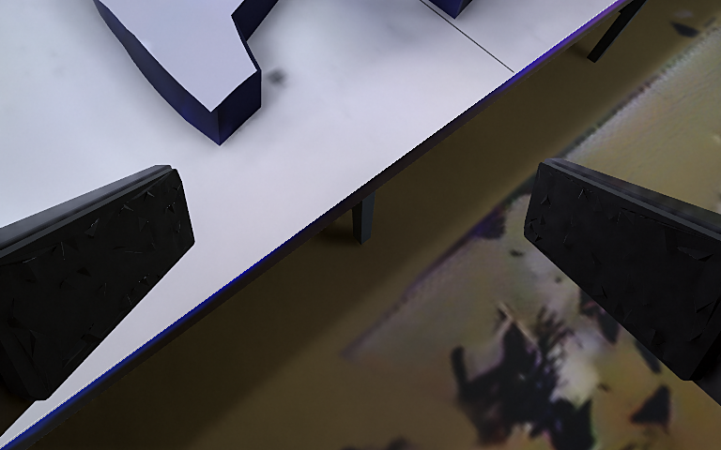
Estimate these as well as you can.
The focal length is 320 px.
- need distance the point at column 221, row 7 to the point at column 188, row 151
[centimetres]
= 10.3
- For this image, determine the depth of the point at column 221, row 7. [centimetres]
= 22.1
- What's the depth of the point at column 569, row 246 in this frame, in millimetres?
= 75
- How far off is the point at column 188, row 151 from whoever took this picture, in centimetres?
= 21.2
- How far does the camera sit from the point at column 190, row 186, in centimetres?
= 20.2
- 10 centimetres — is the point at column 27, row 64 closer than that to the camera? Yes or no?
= No
